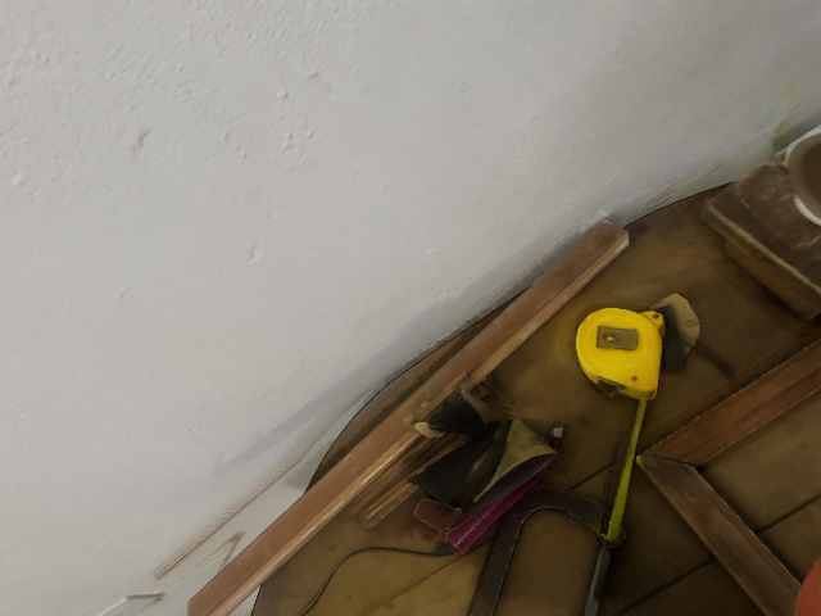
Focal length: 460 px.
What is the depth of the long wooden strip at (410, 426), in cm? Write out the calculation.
True size ≈ 4.3 cm
Edge pixels: (395, 410), (420, 437)
Size in pixels = √((420 - 395)² + (437 - 410)²) = 37 px
Depth = focal length × true size / size in pixels = 460 × 4.3 / 37 = 53.5 cm
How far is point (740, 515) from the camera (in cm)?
44.2
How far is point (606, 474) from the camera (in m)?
0.499
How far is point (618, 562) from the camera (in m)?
0.460
